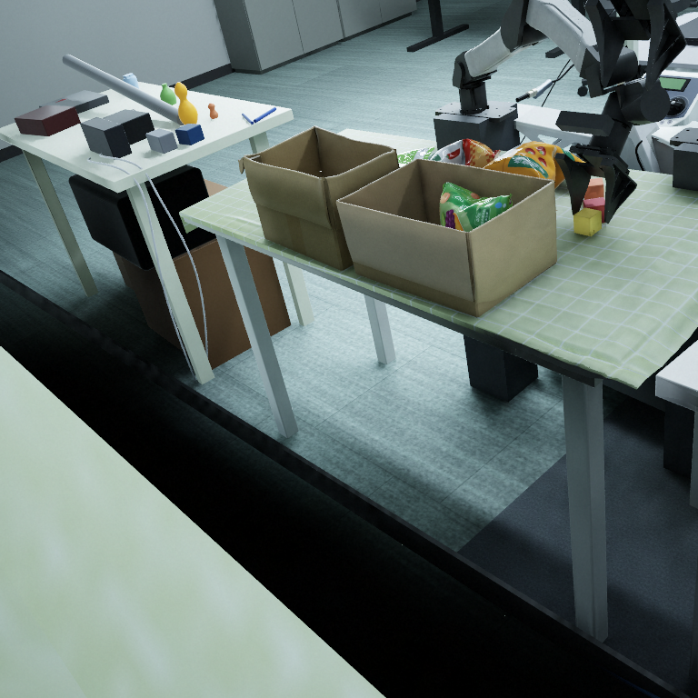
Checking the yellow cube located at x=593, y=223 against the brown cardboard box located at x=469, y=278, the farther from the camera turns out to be the yellow cube.
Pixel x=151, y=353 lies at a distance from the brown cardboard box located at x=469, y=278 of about 1.87 metres.
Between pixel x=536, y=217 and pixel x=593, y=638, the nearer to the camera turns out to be pixel x=536, y=217.
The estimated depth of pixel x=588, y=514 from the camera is 1.28 metres.
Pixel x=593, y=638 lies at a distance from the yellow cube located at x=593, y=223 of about 0.76 metres.
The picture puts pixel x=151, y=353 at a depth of 2.79 metres.
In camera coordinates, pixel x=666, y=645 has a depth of 1.46 metres.
